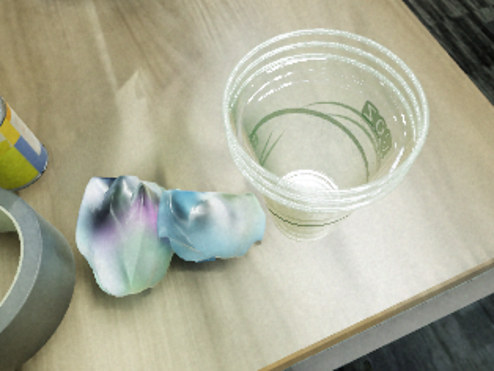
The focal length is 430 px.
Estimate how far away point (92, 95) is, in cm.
35.8
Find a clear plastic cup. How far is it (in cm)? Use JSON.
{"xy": [294, 112], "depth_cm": 25.8}
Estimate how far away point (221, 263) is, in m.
0.284
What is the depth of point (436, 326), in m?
1.261
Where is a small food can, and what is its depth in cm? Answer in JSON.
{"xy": [10, 143], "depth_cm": 27.9}
